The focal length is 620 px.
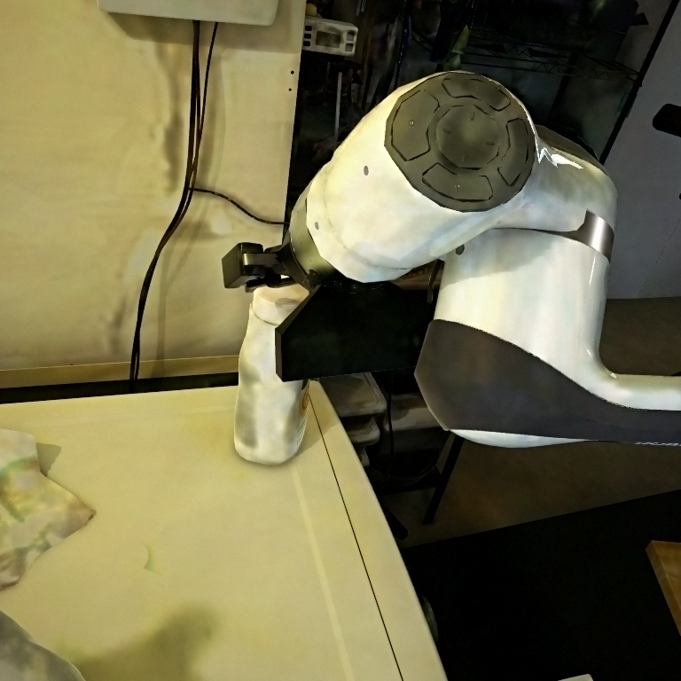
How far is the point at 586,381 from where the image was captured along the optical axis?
325mm

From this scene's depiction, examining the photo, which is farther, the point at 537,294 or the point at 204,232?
the point at 204,232

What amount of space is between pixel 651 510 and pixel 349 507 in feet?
5.84

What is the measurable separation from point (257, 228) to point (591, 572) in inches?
63.14

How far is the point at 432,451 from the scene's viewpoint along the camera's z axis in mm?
1827

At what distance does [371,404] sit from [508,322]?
1.24 m

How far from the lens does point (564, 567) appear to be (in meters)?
1.88

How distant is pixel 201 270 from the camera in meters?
0.87

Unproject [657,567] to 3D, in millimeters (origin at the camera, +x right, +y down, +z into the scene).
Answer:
(524, 376, 1018)

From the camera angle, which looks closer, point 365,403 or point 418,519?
point 365,403

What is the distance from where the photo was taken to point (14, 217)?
0.75 meters

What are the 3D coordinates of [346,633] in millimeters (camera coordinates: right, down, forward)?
(6, 290, 609)

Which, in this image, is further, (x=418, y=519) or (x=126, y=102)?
(x=418, y=519)

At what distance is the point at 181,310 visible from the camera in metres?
0.90

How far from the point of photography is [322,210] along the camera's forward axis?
0.37 metres

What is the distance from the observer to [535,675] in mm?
1605

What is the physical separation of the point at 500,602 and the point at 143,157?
5.123 feet

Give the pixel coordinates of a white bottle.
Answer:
(263, 403)
